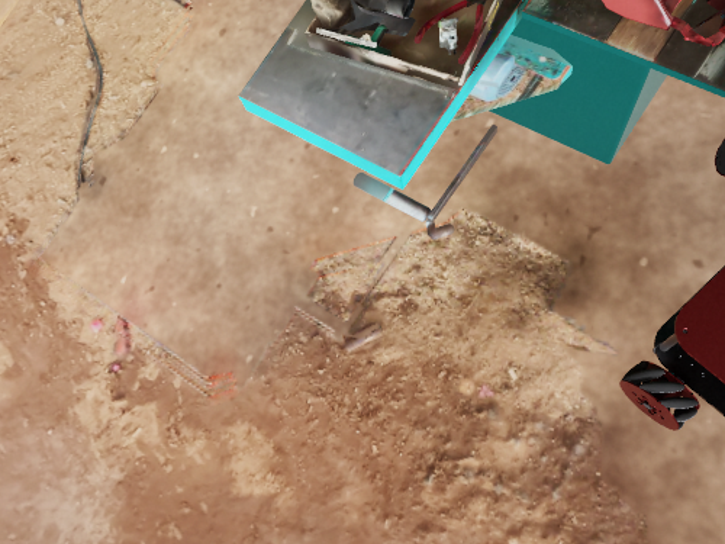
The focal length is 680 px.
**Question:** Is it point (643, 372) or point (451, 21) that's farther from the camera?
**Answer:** point (643, 372)

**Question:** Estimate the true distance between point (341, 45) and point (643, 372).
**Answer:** 1.13 m

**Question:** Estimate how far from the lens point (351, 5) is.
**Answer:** 1.16 m

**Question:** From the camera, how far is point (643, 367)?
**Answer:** 1.78 m

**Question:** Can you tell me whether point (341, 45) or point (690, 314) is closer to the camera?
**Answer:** point (341, 45)

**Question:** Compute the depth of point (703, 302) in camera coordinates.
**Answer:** 1.61 m

